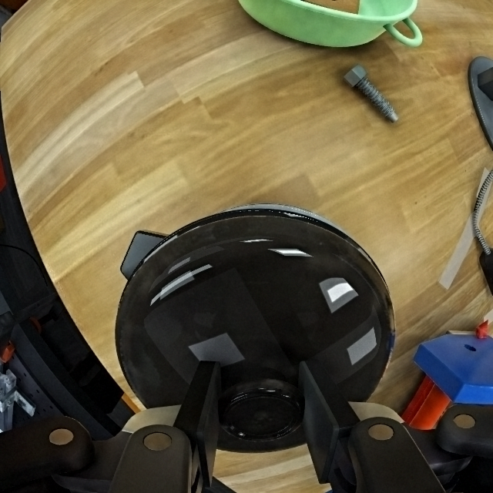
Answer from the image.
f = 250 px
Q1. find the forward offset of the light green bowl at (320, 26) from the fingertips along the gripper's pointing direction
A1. The light green bowl: 0.032 m.

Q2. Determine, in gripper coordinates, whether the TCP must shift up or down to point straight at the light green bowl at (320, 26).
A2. Move the gripper up.

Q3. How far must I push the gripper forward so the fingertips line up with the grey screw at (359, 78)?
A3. 0.055 m ahead.

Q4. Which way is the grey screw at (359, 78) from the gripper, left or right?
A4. Right.

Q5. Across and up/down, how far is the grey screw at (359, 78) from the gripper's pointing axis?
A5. You'd move 0.076 m right and 0.170 m up.

